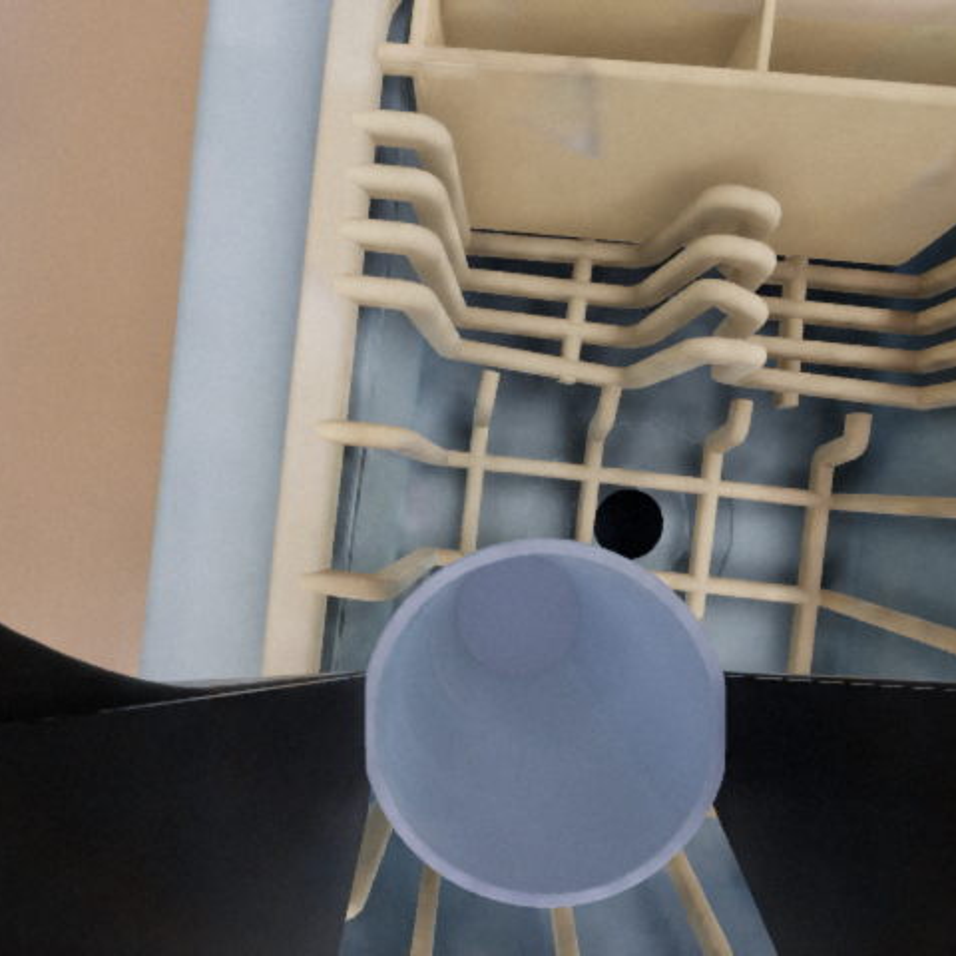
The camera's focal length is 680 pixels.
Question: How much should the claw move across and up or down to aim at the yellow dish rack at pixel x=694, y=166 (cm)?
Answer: 3.2 right, then 6.9 up

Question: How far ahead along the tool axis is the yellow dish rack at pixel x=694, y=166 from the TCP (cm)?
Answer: 6.0

